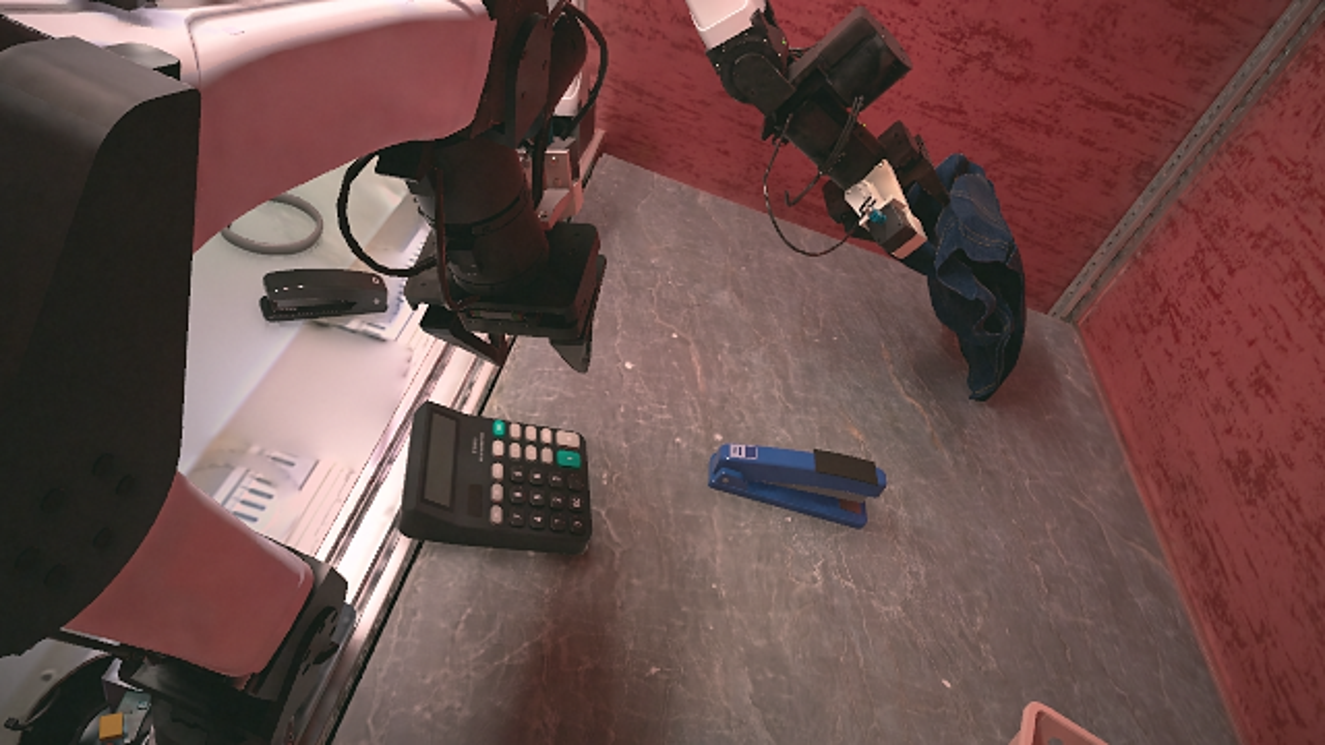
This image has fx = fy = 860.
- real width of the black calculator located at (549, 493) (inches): 5.7
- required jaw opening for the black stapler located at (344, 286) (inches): 1.7
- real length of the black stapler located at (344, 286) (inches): 4.1
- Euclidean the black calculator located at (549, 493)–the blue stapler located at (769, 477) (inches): 7.9
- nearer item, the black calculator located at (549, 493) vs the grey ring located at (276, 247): black calculator
